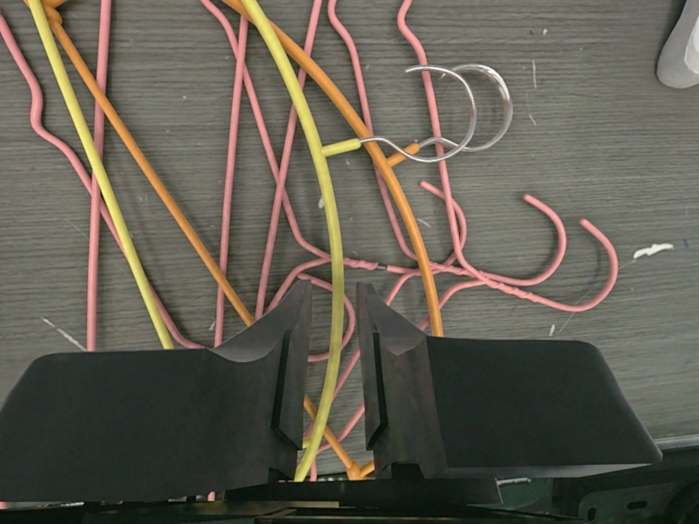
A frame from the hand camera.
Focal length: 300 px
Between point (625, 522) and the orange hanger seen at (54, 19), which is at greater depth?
The farther one is point (625, 522).
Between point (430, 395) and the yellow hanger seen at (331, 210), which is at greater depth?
The farther one is the yellow hanger seen at (331, 210).
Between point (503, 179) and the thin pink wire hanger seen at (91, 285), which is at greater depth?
The farther one is point (503, 179).
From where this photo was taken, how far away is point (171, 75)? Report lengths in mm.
The depth is 166 mm.
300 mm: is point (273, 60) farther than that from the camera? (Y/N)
N
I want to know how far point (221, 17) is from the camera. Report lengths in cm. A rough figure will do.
About 16 cm from the camera.
